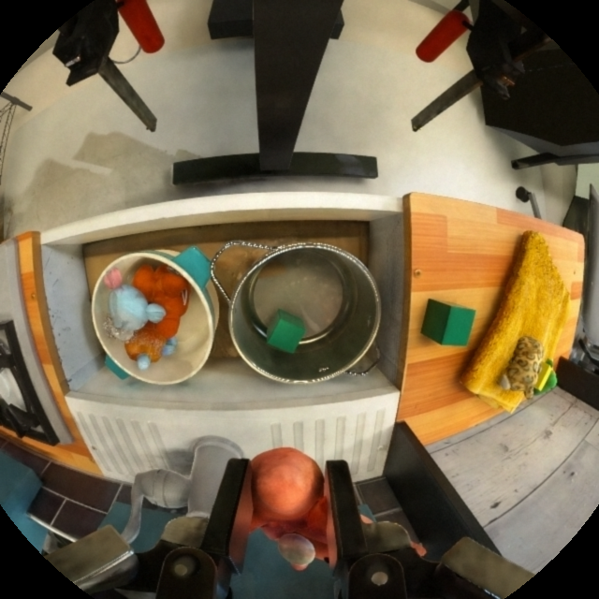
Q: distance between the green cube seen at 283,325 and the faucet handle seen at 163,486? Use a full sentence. A straight line from the green cube seen at 283,325 to the faucet handle seen at 163,486 would be 0.177 m long.
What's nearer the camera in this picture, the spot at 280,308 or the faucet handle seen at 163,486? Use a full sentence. Comparing how far the spot at 280,308 and the faucet handle seen at 163,486 are from the camera, the nearer is the faucet handle seen at 163,486.
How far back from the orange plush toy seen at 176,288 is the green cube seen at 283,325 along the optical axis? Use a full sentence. The additional distance from the camera to the green cube seen at 283,325, beyond the orange plush toy seen at 176,288, is 0.051 m.
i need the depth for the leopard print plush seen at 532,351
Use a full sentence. Seen from the camera, the leopard print plush seen at 532,351 lies at a depth of 0.163 m.
